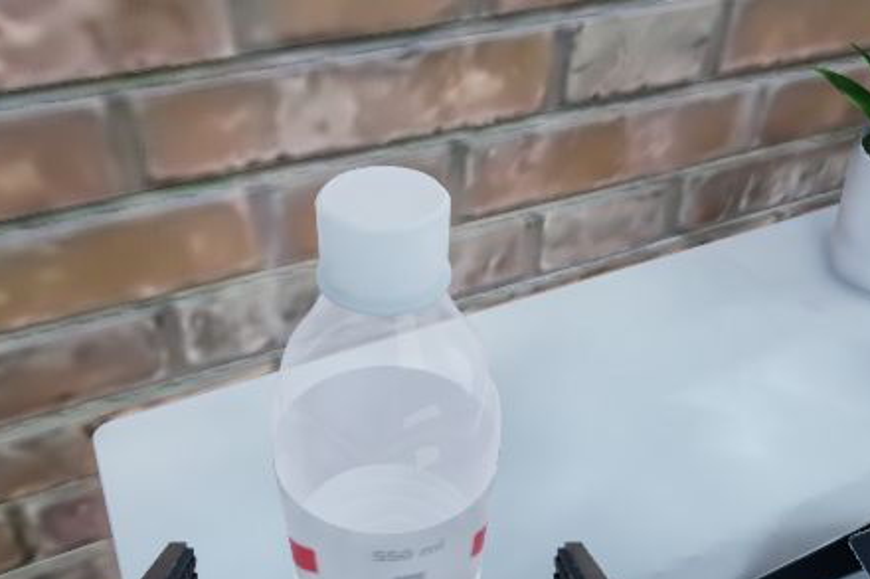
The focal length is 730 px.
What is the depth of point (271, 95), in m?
0.364
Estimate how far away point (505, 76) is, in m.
0.414
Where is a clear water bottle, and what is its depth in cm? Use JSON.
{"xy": [394, 402], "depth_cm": 17.4}
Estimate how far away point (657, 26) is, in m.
0.439
